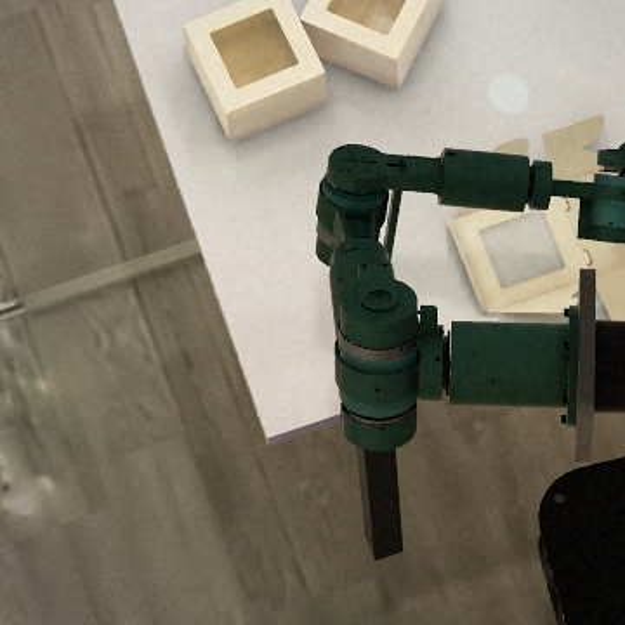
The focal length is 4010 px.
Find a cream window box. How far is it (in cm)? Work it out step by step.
Location: (278, 56)
Edges: (232, 5), (281, 121)
Size in pixels = √((281 − 232)² + (121 − 5)²) = 126 px
Real size ≈ 14.2 cm
Distance = focal length × real size ÷ size in pixels = 4010 × 14.2 ÷ 126 = 451.9 cm
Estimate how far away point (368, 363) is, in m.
3.80
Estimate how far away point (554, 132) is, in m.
4.48
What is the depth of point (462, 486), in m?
5.25
